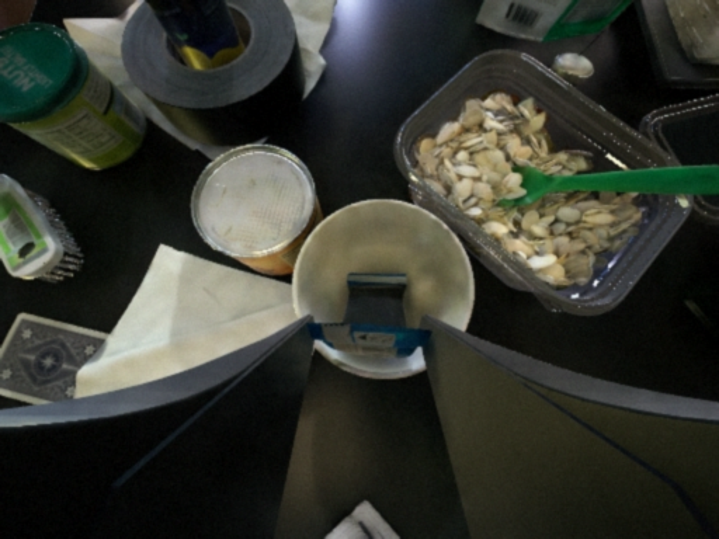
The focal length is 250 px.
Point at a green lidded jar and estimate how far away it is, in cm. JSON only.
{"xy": [101, 139], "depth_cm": 22.7}
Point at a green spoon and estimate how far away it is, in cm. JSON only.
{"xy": [532, 183], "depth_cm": 19.9}
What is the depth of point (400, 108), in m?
0.267
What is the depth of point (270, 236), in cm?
17.3
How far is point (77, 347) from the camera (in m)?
0.211
